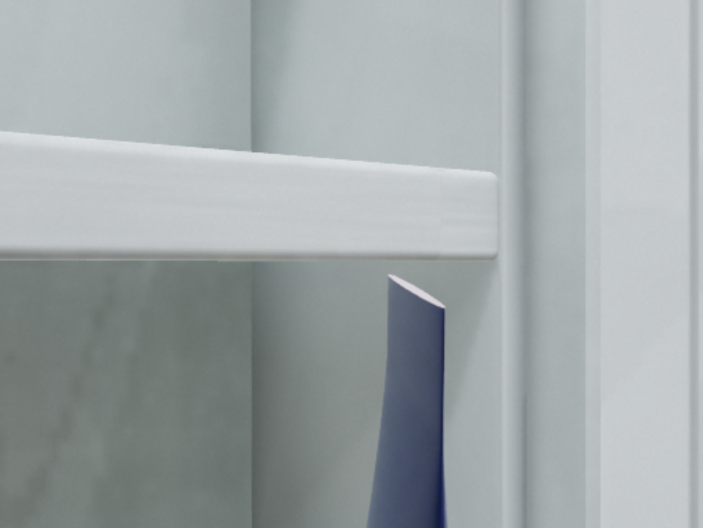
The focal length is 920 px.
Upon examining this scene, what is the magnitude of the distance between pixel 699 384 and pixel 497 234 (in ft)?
0.165

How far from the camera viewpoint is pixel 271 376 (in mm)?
239

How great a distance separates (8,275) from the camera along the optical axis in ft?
0.697

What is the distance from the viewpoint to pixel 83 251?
12.6 cm

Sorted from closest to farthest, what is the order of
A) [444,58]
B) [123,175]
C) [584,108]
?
[123,175] < [584,108] < [444,58]

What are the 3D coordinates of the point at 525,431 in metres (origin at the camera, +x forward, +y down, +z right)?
(0.171, 0.031, 0.032)

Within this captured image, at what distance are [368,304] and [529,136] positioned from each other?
0.181 ft

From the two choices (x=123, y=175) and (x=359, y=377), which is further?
(x=359, y=377)

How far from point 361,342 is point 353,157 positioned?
42mm

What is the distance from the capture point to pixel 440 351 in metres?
0.066

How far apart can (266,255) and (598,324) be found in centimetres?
5.9

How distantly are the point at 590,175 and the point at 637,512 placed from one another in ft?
0.201

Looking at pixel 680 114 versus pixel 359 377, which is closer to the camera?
pixel 680 114

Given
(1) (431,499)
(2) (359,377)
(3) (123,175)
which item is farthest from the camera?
(2) (359,377)

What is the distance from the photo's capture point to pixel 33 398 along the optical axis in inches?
8.49

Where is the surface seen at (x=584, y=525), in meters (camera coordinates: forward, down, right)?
(0.158, 0.046, 0.041)

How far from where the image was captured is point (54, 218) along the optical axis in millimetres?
123

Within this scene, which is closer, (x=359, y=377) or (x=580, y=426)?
(x=580, y=426)

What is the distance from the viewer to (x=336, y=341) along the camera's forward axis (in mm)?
213

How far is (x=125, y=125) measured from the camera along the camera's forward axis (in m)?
0.227

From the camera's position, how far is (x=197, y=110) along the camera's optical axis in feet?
0.779

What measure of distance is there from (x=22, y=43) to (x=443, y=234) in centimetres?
11.4

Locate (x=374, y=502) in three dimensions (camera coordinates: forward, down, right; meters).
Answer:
(0.095, 0.025, 0.002)
